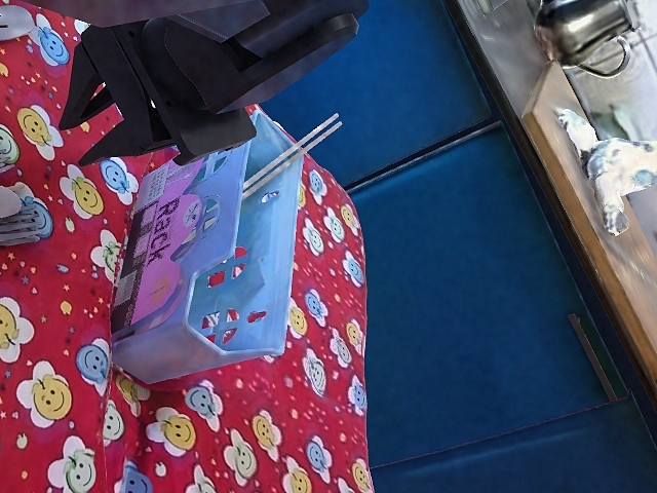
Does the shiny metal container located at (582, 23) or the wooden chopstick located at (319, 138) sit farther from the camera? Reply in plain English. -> The farther one is the shiny metal container.
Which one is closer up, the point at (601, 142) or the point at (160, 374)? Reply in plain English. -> Pretty sure it's the point at (160, 374).
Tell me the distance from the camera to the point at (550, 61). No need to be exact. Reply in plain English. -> 1.36 m from the camera.
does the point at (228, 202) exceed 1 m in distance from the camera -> no
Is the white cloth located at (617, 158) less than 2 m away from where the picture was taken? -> yes
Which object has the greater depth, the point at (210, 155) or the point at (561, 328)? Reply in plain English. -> The point at (561, 328) is deeper.
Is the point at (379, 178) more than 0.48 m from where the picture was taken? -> yes
